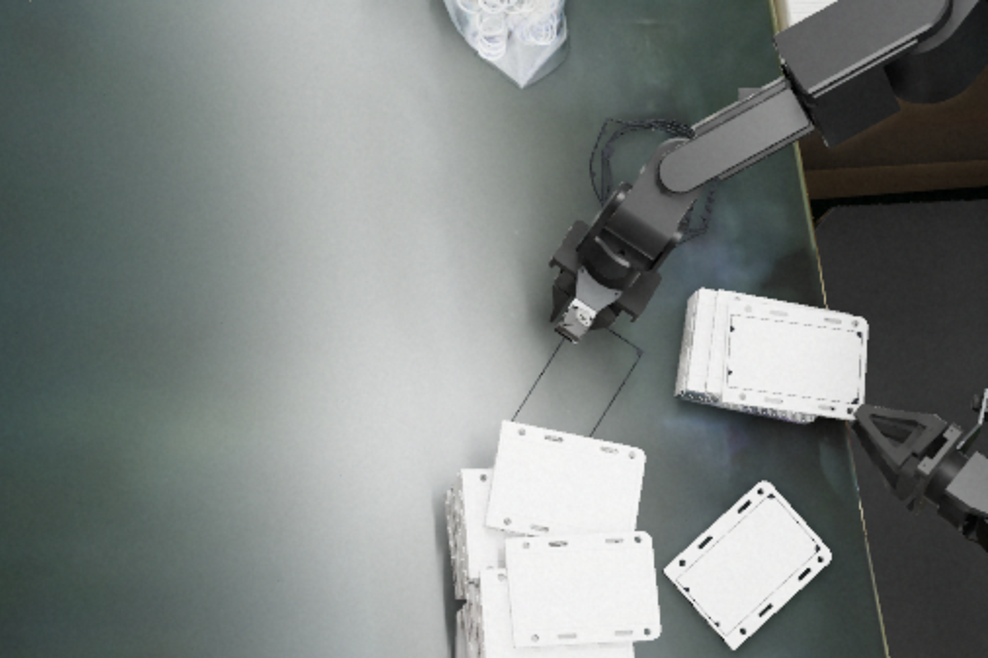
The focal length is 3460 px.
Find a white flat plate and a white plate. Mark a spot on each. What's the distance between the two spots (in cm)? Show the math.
White flat plate: at (830, 364), depth ≈ 342.7 cm
White plate: at (768, 535), depth ≈ 342.8 cm
Offset in the image plane ≈ 18.1 cm
Depth offset = 342.8 - 342.7 = 0.1 cm
Total distance = √(offset in the image plane² + depth offset²) = √(18.1² + 0.1²) = 18.1 cm
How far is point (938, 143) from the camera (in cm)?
406.4
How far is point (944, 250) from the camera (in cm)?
406.4
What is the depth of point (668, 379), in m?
3.449
